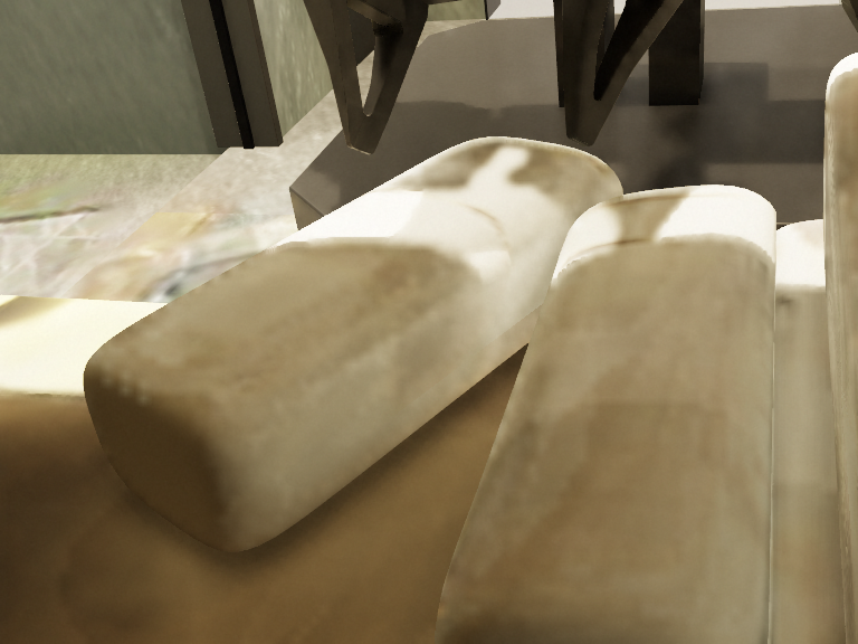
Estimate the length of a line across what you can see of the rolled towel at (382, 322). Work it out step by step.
Physical size ≈ 22.4 cm
Opposite edges: (121, 479), (619, 181)
Size in pixels = √((619 - 121)² + (479 - 181)²) = 580 px
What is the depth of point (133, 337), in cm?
33.2
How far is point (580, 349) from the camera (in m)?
0.290
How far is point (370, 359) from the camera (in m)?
0.326
